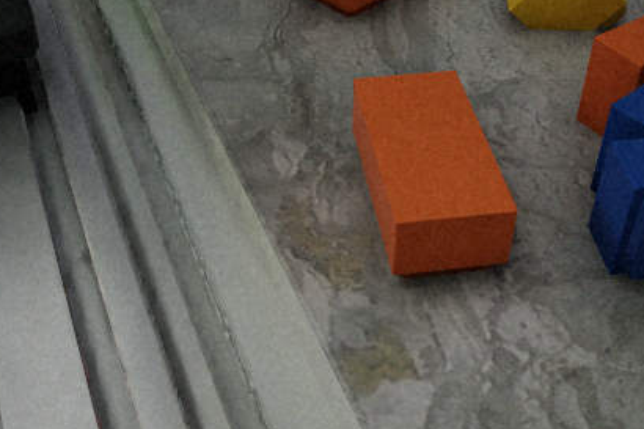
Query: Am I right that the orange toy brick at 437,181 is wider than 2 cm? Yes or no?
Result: yes
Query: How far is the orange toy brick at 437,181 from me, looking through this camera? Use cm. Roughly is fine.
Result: 24 cm
